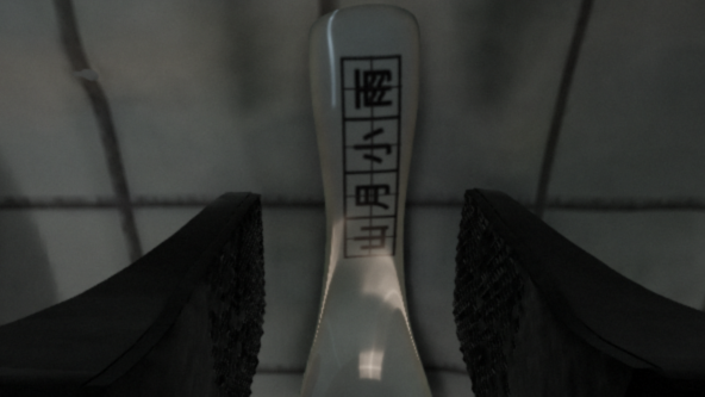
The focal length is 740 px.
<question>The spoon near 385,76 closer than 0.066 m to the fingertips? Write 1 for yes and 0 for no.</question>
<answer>1</answer>
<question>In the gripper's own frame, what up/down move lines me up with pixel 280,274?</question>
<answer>0.021 m down</answer>
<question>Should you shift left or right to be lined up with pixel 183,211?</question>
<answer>Left</answer>
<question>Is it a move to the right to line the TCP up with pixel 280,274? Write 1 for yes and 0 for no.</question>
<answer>0</answer>
